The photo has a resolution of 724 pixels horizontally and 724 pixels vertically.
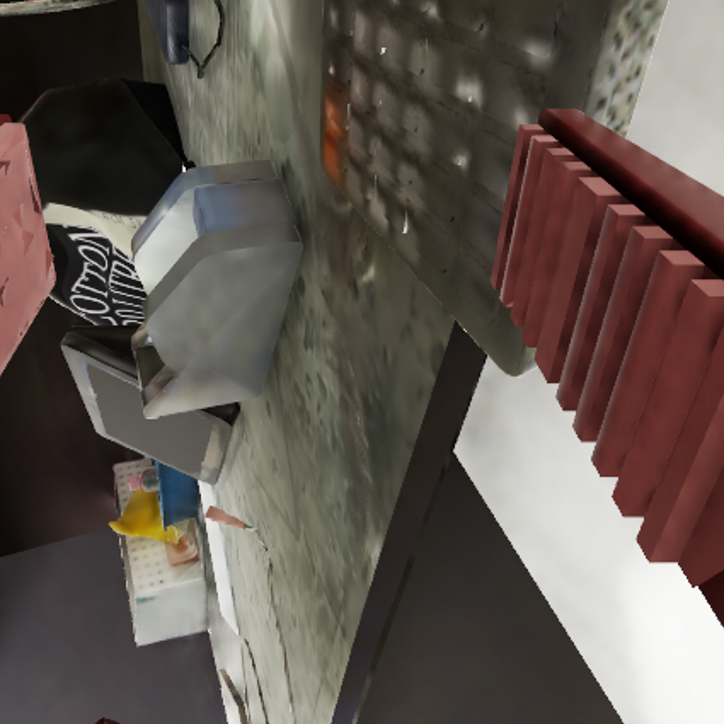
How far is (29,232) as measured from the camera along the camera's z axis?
66 mm

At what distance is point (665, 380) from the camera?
4.8 cm

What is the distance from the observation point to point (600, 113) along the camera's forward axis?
11.6 centimetres

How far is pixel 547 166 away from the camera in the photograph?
0.065 m

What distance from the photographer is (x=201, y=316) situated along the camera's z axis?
33.9 cm

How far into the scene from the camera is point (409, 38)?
0.156 m

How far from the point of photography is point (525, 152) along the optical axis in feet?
0.234

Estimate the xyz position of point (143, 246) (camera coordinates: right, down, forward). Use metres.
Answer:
(-0.121, -0.064, 0.334)

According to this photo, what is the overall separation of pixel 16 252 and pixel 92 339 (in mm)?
546

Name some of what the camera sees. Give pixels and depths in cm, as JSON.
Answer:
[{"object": "white perforated organizer", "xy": [179, 605], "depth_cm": 121.1}]

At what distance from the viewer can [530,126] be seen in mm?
71

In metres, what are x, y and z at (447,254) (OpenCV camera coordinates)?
(0.020, -0.028, 0.167)

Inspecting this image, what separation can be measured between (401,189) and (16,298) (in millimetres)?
134

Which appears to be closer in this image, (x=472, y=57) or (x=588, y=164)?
(x=588, y=164)

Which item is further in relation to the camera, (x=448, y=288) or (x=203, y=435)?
(x=203, y=435)

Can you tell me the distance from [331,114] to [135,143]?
1.460 feet

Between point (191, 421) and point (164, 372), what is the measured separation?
0.180 m

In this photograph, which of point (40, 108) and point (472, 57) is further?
point (40, 108)
